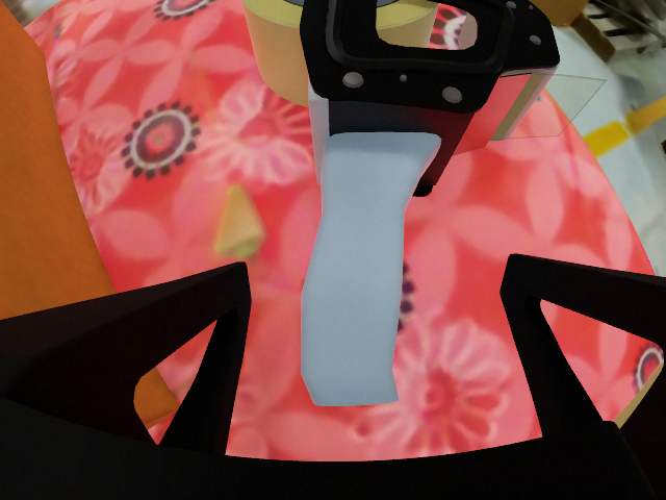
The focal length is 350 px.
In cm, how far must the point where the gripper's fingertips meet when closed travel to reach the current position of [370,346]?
2.5

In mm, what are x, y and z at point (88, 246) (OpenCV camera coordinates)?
(-137, -2, 161)

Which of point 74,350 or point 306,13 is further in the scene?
point 306,13

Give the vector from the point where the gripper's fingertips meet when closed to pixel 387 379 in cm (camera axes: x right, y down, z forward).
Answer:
(0.4, 3.4, 0.9)

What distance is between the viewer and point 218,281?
7.2 centimetres

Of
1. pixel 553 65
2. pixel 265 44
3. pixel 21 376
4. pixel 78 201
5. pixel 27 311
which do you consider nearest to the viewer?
pixel 21 376

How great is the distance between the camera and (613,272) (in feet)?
0.176

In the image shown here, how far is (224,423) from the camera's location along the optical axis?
0.072 metres

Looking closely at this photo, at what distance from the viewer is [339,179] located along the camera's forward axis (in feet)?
0.413

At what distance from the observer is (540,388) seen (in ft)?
0.238

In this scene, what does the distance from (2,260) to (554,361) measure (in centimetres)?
17.7

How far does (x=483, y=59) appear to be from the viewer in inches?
4.57

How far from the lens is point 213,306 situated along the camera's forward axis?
69 mm

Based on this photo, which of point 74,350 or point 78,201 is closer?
point 74,350

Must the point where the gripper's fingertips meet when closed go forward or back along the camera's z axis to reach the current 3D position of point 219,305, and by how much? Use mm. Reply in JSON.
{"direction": "back", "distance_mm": 25}

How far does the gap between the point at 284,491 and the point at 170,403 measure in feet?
0.523

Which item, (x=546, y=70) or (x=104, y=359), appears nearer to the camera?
(x=104, y=359)

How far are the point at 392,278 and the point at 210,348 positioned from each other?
63 millimetres

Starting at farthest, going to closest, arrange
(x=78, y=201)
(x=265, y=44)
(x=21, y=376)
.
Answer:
(x=78, y=201) → (x=265, y=44) → (x=21, y=376)

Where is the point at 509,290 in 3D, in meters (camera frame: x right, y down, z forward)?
(0.052, 0.012, 0.093)

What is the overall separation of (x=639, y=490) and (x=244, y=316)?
0.299 ft

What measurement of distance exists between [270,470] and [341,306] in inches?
3.75

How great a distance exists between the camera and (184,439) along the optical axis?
0.065m

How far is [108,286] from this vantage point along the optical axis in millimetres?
158

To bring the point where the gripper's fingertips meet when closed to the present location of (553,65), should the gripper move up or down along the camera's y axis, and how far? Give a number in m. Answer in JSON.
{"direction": "up", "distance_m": 0.091}

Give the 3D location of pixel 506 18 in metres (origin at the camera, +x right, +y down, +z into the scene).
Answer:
(0.081, -0.109, 0.123)

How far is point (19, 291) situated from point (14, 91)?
15.8cm
